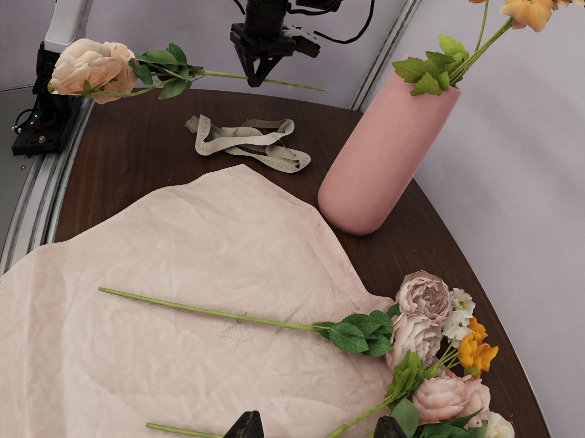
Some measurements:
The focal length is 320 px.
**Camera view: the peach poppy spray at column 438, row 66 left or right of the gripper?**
right

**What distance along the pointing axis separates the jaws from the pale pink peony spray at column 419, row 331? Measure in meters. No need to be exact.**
0.24

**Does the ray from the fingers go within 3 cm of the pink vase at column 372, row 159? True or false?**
false

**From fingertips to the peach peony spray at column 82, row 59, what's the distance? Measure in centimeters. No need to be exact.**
38

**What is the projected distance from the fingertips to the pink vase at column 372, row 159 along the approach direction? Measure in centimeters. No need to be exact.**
36

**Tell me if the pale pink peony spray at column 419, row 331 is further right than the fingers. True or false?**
true

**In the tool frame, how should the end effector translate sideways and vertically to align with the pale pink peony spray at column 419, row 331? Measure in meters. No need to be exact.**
0.11 right, then 0.14 down

